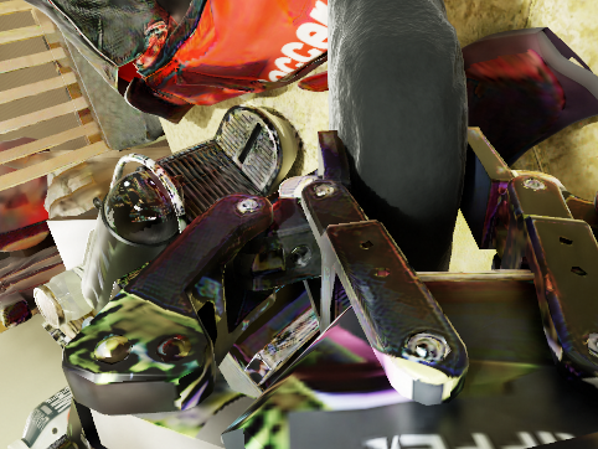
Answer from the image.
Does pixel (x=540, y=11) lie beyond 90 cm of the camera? no
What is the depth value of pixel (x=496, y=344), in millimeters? About 87 mm from the camera.
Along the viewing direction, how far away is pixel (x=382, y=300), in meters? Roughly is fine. Depth: 0.09 m.
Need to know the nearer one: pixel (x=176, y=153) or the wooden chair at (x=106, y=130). It looks like pixel (x=176, y=153) is nearer.
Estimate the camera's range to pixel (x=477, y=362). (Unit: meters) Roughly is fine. I'd say 0.08 m.
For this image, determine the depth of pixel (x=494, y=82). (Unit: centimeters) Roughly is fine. Roughly 40 cm from the viewpoint.
